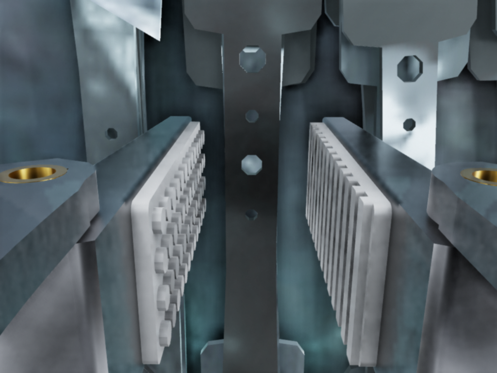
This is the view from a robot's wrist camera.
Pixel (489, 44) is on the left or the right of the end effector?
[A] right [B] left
A
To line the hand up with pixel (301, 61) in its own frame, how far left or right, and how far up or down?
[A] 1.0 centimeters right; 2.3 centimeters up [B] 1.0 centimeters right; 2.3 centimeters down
A
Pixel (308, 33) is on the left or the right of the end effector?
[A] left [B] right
B
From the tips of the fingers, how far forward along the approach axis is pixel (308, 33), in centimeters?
1.0 centimeters
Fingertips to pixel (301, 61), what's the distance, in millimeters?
27 millimeters
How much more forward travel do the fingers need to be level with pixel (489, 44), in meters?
0.010 meters
